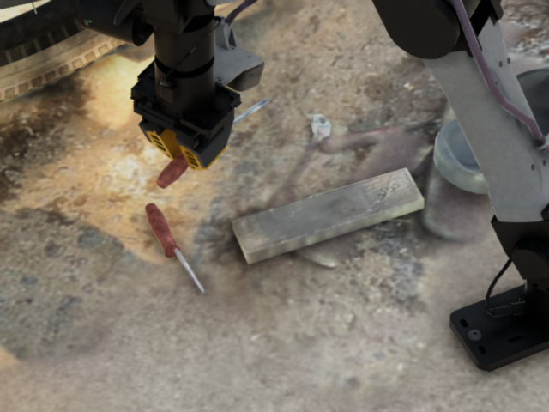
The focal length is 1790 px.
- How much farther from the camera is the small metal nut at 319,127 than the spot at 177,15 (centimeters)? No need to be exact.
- 29 centimeters more distance.
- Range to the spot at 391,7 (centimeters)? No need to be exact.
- The spot at 391,7 sits about 146 centimeters away.
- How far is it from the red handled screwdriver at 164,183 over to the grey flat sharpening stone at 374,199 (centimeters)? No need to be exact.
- Best guess: 21 centimeters.
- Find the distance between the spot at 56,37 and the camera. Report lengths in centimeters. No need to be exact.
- 198 centimeters from the camera.
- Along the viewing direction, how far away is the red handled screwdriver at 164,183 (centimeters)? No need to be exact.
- That's 176 centimeters.
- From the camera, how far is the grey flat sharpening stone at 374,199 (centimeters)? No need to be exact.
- That's 181 centimeters.
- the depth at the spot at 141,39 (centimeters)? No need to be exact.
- It's about 169 centimeters away.
